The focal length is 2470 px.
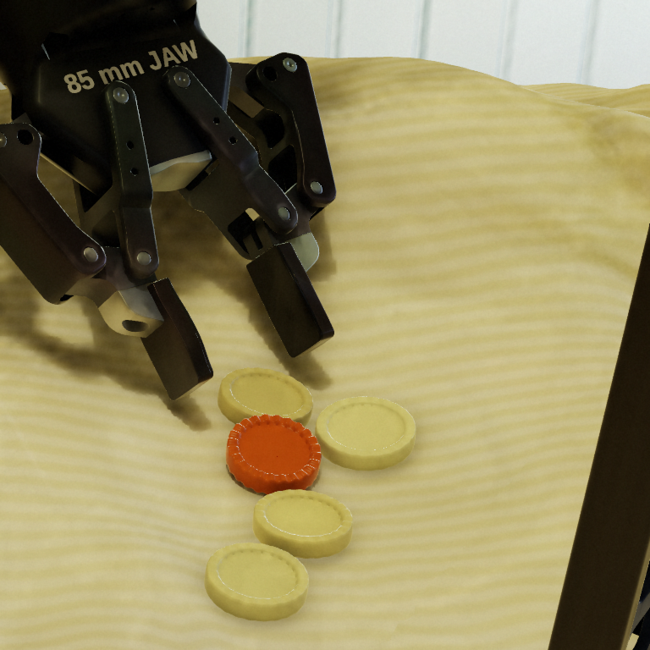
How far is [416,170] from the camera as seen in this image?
89.8 centimetres

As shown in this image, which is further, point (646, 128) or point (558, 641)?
point (646, 128)

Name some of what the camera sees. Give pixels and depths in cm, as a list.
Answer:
- yellow chip (303, 515): 78.4 cm
- red-orange chip (259, 454): 80.7 cm

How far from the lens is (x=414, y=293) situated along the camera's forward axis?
34.77 inches

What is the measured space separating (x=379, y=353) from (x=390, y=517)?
87 millimetres

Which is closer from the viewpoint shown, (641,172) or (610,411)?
(610,411)

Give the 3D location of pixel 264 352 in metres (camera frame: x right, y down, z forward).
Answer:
(-0.021, 0.010, 0.864)

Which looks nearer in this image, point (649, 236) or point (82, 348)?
point (649, 236)

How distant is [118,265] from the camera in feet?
2.664

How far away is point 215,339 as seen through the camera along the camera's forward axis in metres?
0.865

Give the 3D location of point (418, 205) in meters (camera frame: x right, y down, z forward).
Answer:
(0.034, -0.043, 0.895)

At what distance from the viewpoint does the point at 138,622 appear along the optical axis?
72.9cm

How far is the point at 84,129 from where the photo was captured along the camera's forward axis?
823 mm

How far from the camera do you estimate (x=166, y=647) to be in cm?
72.2

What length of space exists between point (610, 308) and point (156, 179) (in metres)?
0.173

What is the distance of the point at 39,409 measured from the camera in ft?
2.649

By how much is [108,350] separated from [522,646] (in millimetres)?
190

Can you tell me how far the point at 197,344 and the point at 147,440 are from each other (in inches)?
1.40
